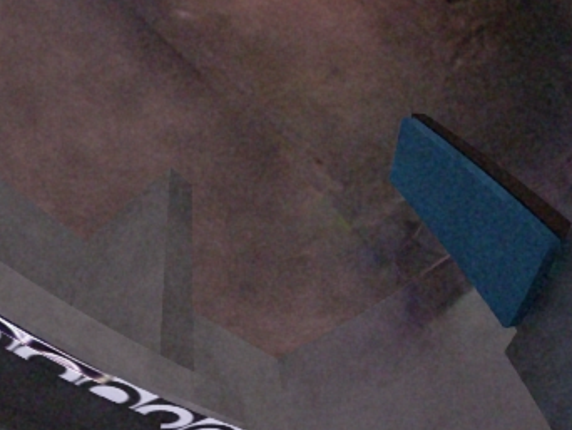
The camera sees the surface at (x=459, y=260) at a depth of 3 inches.
The camera sees the surface at (x=457, y=194) at a depth of 3 inches.
The camera sees the surface at (x=472, y=256) at a depth of 3 inches.
